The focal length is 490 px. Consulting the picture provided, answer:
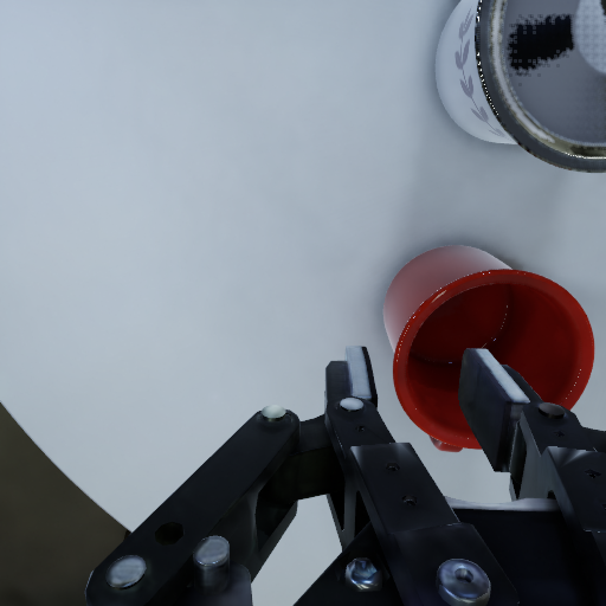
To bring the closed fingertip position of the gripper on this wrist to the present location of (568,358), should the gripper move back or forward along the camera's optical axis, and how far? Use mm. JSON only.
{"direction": "forward", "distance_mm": 68}

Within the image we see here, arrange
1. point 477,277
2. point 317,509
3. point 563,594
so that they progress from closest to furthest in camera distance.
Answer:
point 563,594, point 477,277, point 317,509

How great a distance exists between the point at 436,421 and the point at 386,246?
0.346 ft

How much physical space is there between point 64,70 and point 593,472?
293mm

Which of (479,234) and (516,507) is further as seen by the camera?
(479,234)

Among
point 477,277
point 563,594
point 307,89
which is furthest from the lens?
point 307,89

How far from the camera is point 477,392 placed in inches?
5.76

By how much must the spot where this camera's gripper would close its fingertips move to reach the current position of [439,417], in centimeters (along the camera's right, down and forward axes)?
(3.2, 3.4, 8.2)

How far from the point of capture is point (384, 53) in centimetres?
25.7

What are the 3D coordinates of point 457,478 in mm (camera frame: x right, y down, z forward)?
(108, 123, 345)

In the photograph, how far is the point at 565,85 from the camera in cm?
17.1

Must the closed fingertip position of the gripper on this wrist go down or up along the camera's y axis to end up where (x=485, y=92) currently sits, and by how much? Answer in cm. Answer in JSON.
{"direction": "up", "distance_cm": 9.6}

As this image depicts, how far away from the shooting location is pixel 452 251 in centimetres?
27.1

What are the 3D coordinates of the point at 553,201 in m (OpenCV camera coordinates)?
(0.143, -0.058, 0.281)

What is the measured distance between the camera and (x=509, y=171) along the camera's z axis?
0.276 meters

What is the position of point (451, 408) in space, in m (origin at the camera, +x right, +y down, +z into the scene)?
(0.079, 0.056, 0.262)

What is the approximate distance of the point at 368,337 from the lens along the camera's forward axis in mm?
311

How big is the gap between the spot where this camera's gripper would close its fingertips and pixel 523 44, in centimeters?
11.8

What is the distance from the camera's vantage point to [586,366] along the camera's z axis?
0.226m

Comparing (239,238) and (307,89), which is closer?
(307,89)

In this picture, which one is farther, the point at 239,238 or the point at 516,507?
the point at 239,238

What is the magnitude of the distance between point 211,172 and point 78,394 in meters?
0.173

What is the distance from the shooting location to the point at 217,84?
0.264m

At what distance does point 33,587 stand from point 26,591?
0.026m

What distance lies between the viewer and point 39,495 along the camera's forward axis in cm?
126.3

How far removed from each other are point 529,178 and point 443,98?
68 millimetres

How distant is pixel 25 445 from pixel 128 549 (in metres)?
1.349
